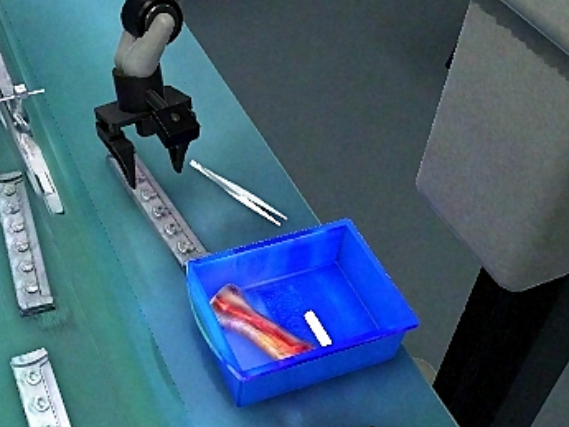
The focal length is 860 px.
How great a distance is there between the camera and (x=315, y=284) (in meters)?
1.007

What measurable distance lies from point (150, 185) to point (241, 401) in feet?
1.054

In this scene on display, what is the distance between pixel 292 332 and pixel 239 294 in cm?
7.0

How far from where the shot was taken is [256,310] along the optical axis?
0.971 m

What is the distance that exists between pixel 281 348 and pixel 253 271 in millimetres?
100

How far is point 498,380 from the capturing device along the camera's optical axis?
1129 millimetres

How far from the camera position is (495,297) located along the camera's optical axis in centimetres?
110.3

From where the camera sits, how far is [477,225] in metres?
0.865

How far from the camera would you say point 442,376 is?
48.84 inches

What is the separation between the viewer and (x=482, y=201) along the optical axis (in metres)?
0.847

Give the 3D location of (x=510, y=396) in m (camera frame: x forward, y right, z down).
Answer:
(1.162, 0.283, 0.229)

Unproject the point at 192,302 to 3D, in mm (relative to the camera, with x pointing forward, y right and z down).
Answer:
(891, -97, 91)

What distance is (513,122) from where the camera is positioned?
773mm
